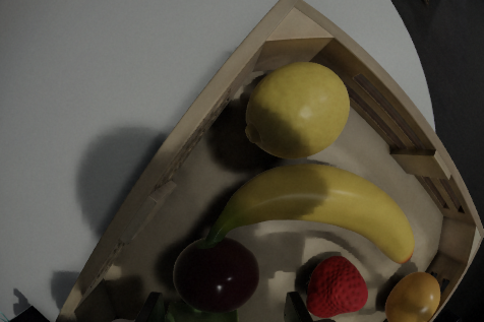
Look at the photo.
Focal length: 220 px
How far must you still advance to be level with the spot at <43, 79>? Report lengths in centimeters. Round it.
About 3 cm
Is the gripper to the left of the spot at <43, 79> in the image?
No
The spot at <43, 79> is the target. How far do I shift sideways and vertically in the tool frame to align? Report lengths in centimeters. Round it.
Left by 17 cm / up by 16 cm
